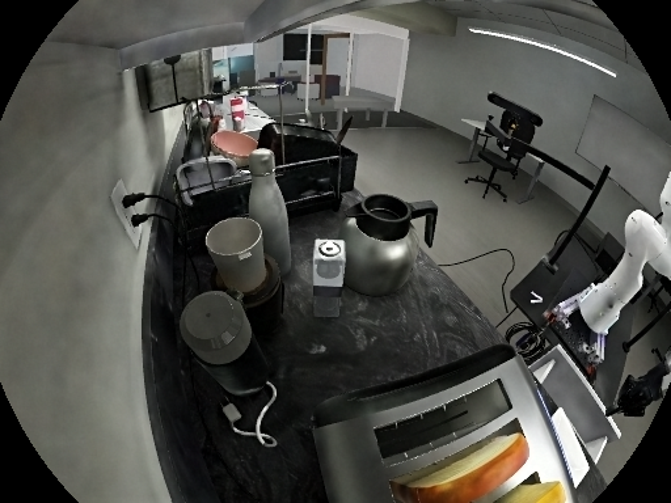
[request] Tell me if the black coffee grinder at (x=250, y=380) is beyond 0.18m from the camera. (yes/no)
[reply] yes
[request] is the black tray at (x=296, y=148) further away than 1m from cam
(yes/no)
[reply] no
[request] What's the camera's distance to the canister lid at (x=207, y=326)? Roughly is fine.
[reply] 0.23m
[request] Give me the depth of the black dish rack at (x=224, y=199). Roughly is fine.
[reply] 0.50m
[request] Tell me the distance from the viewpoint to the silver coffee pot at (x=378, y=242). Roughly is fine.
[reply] 0.42m
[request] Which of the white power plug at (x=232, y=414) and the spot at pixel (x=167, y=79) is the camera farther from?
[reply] the spot at pixel (x=167, y=79)
